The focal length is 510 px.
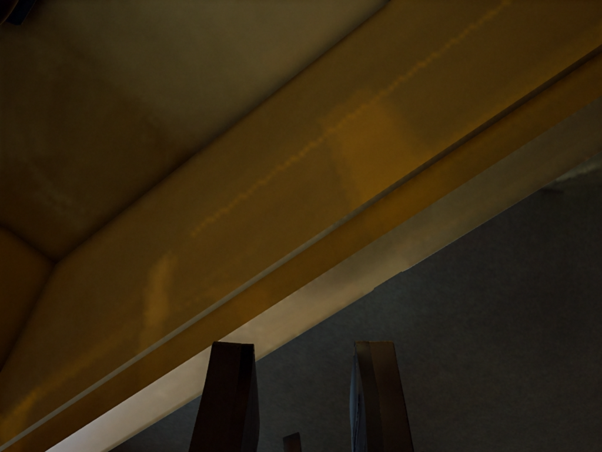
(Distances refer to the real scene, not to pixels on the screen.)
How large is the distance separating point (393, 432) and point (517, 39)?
95 millimetres

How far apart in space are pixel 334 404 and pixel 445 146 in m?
1.288

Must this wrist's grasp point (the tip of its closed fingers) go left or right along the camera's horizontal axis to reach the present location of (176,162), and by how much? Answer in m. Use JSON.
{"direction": "left", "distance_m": 0.057}

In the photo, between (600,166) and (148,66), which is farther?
(600,166)

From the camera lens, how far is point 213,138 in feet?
0.732

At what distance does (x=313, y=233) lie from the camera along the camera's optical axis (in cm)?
12.0

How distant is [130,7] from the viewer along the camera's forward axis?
191 millimetres

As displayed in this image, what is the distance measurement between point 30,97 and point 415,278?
96.8cm

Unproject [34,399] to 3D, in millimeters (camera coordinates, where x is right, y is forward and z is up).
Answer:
(-83, 158, -54)

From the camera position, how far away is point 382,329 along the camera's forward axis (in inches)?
45.95

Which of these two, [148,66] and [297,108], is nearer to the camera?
[297,108]

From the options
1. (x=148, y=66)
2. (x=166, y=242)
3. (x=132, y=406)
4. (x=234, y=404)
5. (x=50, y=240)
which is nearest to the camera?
(x=234, y=404)

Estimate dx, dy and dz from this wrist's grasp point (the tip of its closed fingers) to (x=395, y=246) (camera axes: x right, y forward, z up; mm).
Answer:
(20, 10, 23)

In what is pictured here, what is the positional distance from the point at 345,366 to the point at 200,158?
108.7 centimetres

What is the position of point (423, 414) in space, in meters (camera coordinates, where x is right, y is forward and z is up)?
(0.330, 1.360, -0.507)

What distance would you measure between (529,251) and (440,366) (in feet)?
1.234

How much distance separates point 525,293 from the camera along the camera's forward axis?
45.04 inches

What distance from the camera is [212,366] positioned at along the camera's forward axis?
0.085 m

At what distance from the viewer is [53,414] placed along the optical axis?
145mm

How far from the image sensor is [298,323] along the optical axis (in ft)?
0.384

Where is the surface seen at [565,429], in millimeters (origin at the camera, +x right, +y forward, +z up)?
(765, 1459, -587)

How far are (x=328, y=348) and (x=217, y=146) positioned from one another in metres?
1.030

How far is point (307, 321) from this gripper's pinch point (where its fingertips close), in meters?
0.021

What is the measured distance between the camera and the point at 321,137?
0.153 metres

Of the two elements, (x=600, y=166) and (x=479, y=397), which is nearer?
(x=600, y=166)

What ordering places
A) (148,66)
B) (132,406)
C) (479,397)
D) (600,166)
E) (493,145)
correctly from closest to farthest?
1. (493,145)
2. (132,406)
3. (148,66)
4. (600,166)
5. (479,397)

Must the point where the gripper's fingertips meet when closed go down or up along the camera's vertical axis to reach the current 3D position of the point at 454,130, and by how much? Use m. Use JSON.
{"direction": "up", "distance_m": 0.049}
